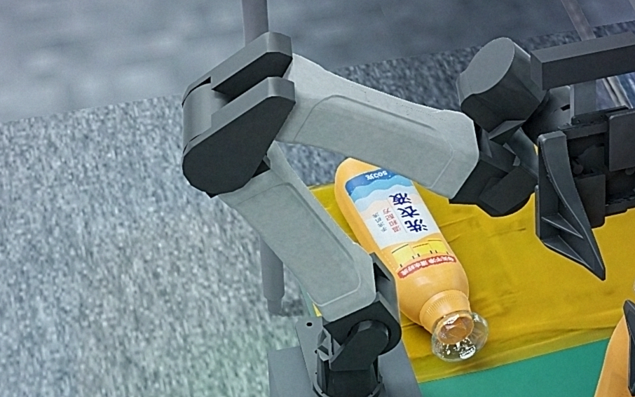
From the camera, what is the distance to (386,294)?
164.1 centimetres

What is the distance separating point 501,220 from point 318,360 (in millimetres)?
417

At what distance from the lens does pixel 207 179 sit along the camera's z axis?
148.0cm

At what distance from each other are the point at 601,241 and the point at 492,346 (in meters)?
0.212

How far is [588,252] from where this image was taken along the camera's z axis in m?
1.388

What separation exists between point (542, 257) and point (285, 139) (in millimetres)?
594

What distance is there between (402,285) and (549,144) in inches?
20.34

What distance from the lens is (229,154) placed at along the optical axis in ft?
4.798

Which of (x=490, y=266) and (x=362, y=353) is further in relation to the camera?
(x=490, y=266)

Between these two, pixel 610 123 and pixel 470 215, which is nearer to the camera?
pixel 610 123

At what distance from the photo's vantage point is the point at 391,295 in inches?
64.82

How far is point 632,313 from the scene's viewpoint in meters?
1.355

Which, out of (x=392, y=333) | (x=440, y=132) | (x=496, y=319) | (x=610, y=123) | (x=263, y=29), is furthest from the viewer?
(x=263, y=29)

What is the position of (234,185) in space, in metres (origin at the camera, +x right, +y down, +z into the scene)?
(-0.072, -0.011, 1.486)

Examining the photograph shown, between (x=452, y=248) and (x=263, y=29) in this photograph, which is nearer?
(x=452, y=248)

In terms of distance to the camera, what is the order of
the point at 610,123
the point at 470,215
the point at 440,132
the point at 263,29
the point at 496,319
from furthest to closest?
the point at 263,29, the point at 470,215, the point at 496,319, the point at 440,132, the point at 610,123

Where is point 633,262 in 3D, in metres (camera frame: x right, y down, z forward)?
(0.361, 0.073, 1.968)

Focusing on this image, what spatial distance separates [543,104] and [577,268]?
518 millimetres

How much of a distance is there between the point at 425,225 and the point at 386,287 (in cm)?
28.7

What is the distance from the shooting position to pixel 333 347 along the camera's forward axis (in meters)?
1.674

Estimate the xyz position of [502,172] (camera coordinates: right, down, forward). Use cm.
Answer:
(16.2, -2.3, 150.9)

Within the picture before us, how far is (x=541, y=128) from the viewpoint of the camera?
148.4 centimetres

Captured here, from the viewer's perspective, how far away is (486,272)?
1.962 meters
